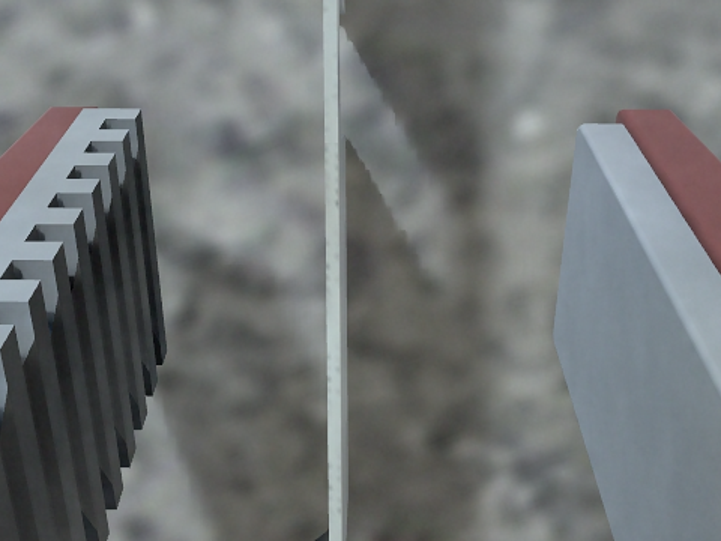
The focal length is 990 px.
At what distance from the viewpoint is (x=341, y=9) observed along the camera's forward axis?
0.255 ft

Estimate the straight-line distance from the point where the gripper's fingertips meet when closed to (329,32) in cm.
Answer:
1.9

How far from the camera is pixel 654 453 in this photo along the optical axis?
50 mm

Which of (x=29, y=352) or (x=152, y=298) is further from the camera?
(x=152, y=298)

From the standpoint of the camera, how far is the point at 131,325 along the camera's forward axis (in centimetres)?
6.5

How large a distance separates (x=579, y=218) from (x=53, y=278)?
0.118 ft

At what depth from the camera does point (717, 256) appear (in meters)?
0.050

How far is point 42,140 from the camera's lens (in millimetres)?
64

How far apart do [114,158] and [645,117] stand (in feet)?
0.116

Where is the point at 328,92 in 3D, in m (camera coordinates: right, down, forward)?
(-0.002, -0.011, 0.059)

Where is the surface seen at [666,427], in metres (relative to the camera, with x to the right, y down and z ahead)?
(0.015, 0.008, 0.048)

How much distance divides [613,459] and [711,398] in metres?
0.017

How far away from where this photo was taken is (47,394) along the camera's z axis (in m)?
0.048

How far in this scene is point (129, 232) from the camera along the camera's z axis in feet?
0.215

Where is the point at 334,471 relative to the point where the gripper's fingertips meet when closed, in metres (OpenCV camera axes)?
(-0.002, 0.015, -0.011)

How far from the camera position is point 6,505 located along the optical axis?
0.140ft

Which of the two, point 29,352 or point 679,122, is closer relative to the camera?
point 29,352

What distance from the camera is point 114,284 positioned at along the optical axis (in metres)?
0.063

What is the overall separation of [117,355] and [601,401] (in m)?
0.030

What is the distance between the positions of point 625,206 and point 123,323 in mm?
32

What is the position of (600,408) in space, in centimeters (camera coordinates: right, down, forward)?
(1.5, 0.9, 6.2)

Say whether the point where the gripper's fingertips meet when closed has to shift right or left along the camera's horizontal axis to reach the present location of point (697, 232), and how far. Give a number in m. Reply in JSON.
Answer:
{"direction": "right", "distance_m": 0.018}
